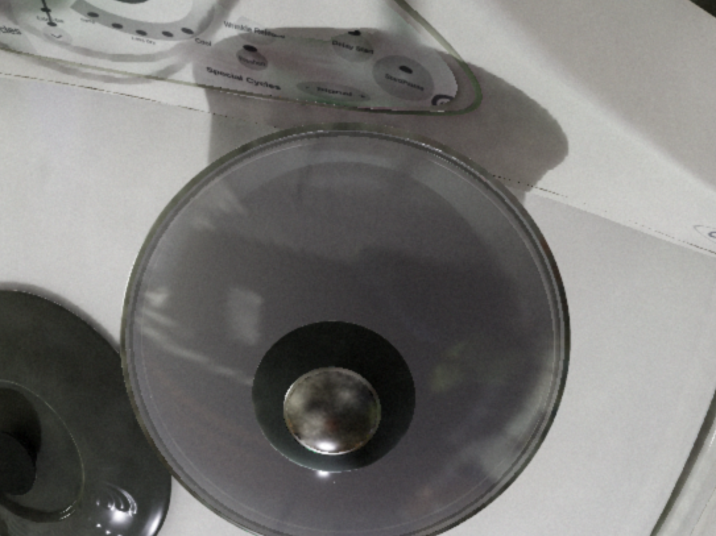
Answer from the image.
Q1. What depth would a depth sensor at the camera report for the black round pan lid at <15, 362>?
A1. Somewhere near 12.1 inches.

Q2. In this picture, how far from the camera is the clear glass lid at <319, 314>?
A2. Close to 7.1 inches.

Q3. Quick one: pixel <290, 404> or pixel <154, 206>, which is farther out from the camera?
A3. My answer is pixel <154, 206>.

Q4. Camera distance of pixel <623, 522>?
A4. Close to 13.9 inches.

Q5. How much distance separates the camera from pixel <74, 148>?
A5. It's about 12.2 inches away.

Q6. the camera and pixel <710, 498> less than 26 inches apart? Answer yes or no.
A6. Yes

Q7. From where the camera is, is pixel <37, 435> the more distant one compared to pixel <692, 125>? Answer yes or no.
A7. Yes

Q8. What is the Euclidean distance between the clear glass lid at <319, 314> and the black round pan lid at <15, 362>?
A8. Looks like 10.4 inches.

